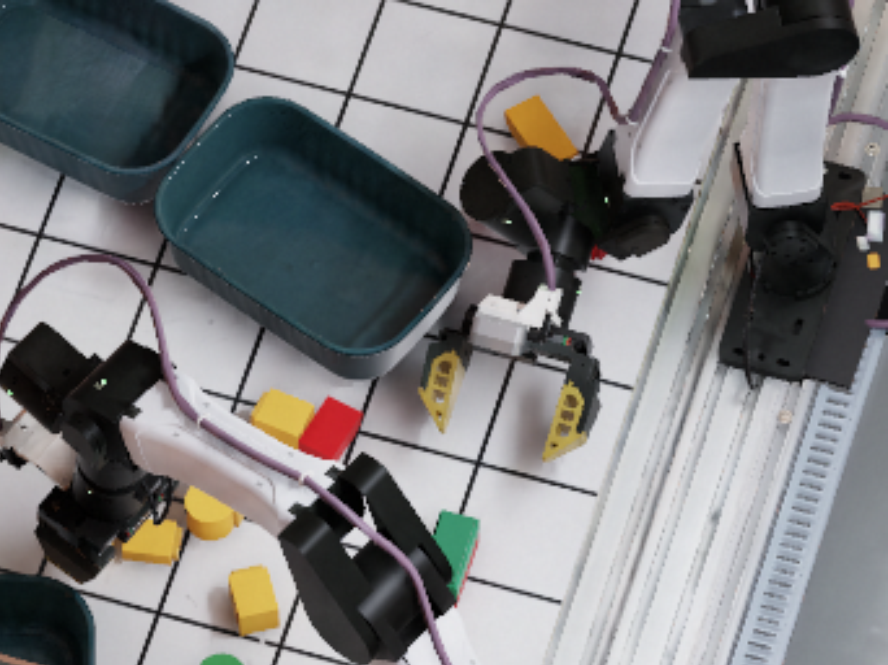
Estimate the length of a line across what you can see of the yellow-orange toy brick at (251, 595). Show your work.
Actual size ≈ 5.0 cm
Edge pixels: (245, 569), (261, 631)
Apparent size = √((261 − 245)² + (631 − 569)²) = 64 px
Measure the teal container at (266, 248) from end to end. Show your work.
Actual size ≈ 24.7 cm
Edge pixels: (185, 150), (438, 319)
Apparent size = √((438 − 185)² + (319 − 150)²) = 304 px
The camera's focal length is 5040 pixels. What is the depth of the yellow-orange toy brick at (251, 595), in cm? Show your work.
Distance = focal length × actual size ÷ apparent size = 5040 × 5.0 ÷ 64 = 393.8 cm
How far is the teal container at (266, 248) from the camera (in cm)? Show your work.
Distance = focal length × actual size ÷ apparent size = 5040 × 24.7 ÷ 304 = 409.5 cm
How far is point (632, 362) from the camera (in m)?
4.009
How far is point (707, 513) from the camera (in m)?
3.950
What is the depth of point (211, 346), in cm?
403.9
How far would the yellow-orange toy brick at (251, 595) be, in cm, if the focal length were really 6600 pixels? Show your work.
Distance = focal length × actual size ÷ apparent size = 6600 × 5.0 ÷ 64 = 515.6 cm
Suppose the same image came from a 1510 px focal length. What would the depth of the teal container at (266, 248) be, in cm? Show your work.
Distance = focal length × actual size ÷ apparent size = 1510 × 24.7 ÷ 304 = 122.7 cm
